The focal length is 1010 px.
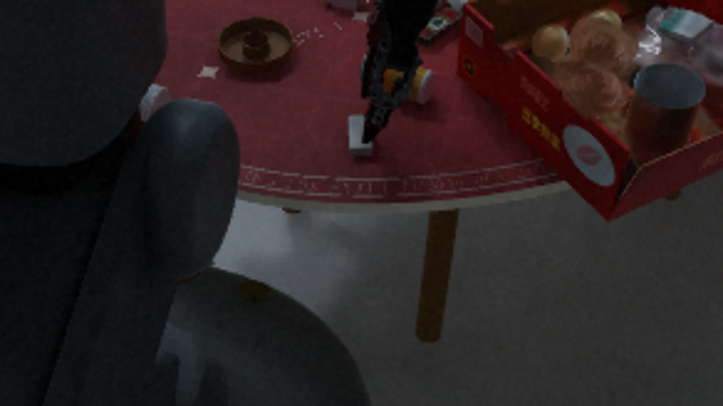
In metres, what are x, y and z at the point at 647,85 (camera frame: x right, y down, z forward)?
(0.291, -0.120, 1.020)

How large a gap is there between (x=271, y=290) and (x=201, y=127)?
1.241ft

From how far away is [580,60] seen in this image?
1033mm

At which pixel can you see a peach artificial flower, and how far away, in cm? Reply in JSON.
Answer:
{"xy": [595, 85], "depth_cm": 100.4}

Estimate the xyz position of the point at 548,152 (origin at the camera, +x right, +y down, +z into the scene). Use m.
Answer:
(0.187, -0.051, 1.004)

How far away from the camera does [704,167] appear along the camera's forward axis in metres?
0.973

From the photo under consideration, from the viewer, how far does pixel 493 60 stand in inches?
40.56

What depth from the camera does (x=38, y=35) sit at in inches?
24.10

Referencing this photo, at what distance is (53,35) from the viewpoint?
61.7 centimetres

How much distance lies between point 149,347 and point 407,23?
1.171 ft

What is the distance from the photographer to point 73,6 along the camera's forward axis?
61.3cm

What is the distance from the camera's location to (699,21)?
106.2 cm

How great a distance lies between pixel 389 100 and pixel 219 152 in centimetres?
19.8

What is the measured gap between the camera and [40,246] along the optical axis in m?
0.740
